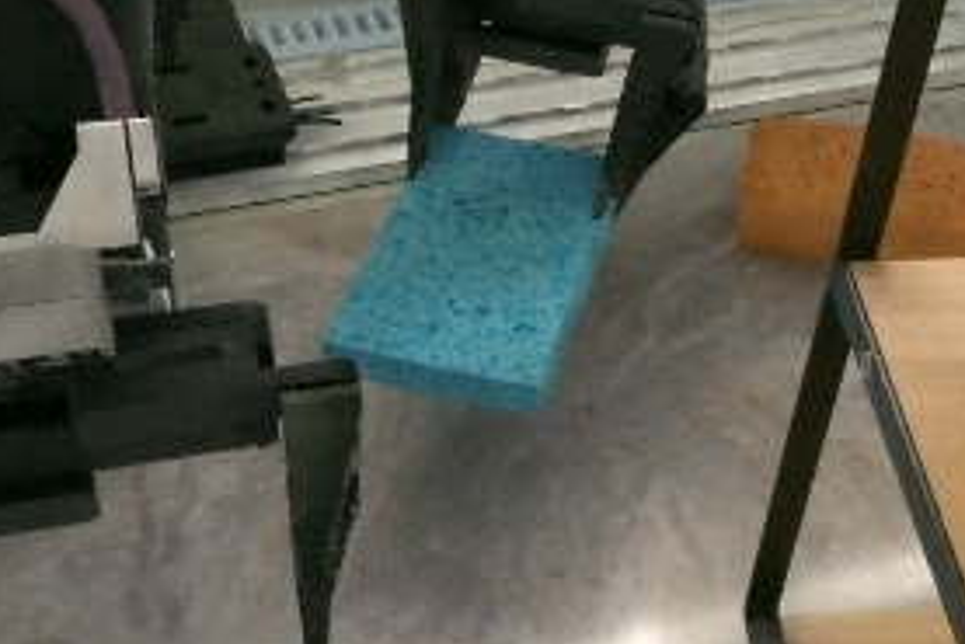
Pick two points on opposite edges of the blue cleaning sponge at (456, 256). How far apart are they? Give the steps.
Actual size ≈ 7.8 cm
Endpoints: (383, 228), (581, 304)
Size in pixels = √((581 − 383)² + (304 − 228)²) = 212 px
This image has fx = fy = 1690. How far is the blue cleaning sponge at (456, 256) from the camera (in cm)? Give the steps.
Depth = focal length × actual size ÷ size in pixels = 1690 × 7.8 ÷ 212 = 62.2 cm
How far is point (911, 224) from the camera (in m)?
0.712
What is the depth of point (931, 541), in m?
0.397
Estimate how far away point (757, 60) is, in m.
0.852
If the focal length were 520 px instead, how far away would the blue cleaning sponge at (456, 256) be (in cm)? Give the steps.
Depth = focal length × actual size ÷ size in pixels = 520 × 7.8 ÷ 212 = 19.1 cm
